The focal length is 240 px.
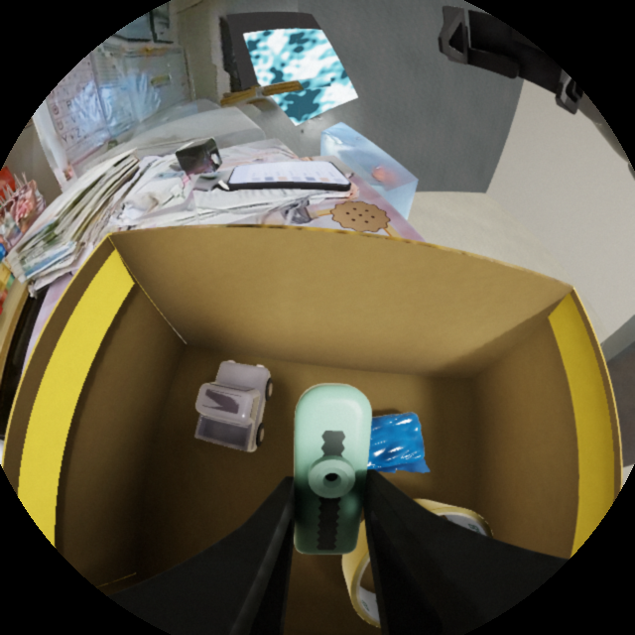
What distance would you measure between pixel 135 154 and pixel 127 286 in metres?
0.514

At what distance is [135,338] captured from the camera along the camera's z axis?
11.5 cm

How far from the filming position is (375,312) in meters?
0.108

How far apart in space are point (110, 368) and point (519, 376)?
23.3 cm

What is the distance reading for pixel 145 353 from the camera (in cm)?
12.5

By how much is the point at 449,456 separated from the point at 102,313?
224mm

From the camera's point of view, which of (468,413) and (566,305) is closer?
(566,305)

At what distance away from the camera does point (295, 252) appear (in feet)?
0.279

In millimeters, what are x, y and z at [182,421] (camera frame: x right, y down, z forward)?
(-96, 74, 141)

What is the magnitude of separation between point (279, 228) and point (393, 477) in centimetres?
15.3

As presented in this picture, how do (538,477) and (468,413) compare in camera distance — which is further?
(468,413)

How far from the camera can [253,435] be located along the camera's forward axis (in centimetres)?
12.2

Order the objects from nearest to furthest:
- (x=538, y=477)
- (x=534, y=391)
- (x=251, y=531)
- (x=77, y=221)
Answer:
(x=251, y=531), (x=538, y=477), (x=534, y=391), (x=77, y=221)

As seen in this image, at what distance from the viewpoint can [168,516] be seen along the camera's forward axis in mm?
101

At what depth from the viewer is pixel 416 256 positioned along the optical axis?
0.078 meters

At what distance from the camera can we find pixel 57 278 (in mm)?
217

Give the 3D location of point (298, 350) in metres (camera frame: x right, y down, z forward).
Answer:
(-0.012, 0.021, 0.152)
